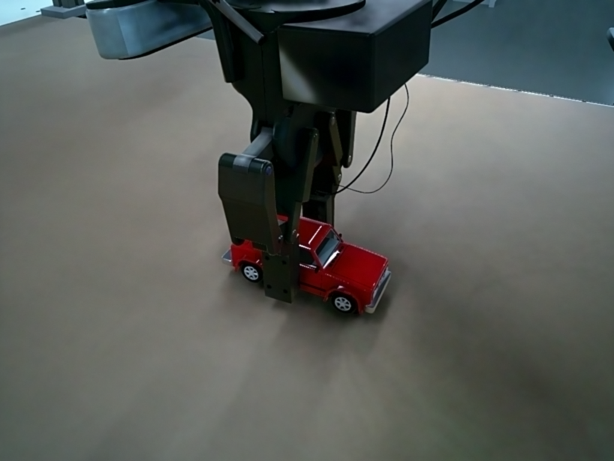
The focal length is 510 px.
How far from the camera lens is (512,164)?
20.63 inches

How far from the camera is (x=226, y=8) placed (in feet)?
0.782

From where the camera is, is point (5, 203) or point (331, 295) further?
point (5, 203)

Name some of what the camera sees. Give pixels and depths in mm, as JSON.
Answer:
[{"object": "red toy car", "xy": [343, 283], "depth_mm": 334}]

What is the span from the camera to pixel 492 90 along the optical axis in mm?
686

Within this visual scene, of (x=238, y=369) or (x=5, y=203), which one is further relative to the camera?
(x=5, y=203)

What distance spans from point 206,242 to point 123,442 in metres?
0.173

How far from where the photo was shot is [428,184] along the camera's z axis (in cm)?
48.9

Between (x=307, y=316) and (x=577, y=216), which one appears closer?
(x=307, y=316)

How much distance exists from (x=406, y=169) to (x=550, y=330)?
22.2 centimetres

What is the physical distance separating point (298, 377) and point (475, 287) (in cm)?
15.2

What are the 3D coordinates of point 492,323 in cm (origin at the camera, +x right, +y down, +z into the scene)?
(12.5, 6.3, 34.5)

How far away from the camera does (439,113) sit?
2.043 feet

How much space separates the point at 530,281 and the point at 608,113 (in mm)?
376

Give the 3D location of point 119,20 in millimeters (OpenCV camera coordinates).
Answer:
(-92, -103, 252)

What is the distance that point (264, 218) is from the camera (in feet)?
0.872

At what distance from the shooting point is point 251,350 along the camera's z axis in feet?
1.059

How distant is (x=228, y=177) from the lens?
10.24 inches
